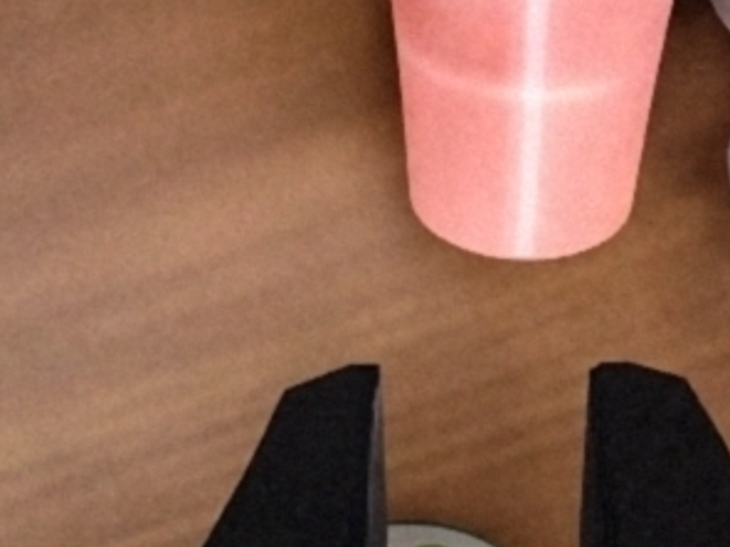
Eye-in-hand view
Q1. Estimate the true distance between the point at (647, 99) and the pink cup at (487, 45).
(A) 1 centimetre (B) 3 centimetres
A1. (B) 3 centimetres

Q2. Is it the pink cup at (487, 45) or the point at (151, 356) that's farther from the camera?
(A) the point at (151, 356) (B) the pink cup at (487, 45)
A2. (A) the point at (151, 356)

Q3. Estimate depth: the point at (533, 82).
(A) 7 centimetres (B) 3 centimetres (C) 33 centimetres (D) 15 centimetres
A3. (D) 15 centimetres

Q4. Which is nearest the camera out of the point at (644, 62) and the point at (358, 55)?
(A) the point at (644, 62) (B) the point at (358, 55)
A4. (A) the point at (644, 62)

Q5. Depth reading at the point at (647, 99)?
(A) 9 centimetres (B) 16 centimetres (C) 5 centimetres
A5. (B) 16 centimetres

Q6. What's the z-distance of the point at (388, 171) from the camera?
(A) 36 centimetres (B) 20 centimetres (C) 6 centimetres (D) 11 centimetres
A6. (B) 20 centimetres

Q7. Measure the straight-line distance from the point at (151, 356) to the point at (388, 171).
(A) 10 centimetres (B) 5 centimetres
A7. (B) 5 centimetres

